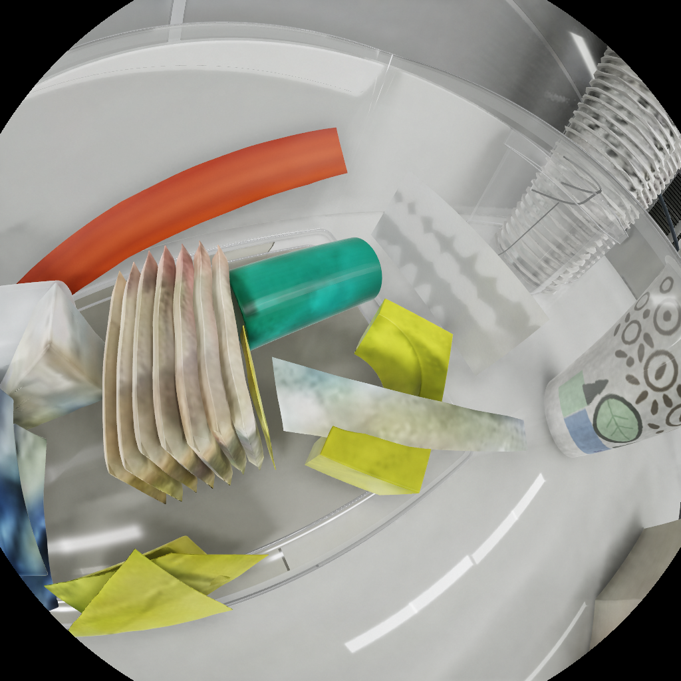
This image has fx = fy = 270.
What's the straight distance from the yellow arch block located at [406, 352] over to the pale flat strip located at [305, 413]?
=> 1.7 inches
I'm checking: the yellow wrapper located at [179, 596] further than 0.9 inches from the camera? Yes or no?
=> yes
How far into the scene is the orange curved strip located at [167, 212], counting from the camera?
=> 3.6 inches
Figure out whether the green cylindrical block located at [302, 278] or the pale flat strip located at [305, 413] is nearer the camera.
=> the pale flat strip
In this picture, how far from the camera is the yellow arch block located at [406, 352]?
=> 3.6 inches
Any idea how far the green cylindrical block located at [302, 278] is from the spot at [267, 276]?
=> 0.5 inches
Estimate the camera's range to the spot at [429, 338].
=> 3.6 inches
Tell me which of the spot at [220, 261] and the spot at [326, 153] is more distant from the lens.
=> the spot at [326, 153]
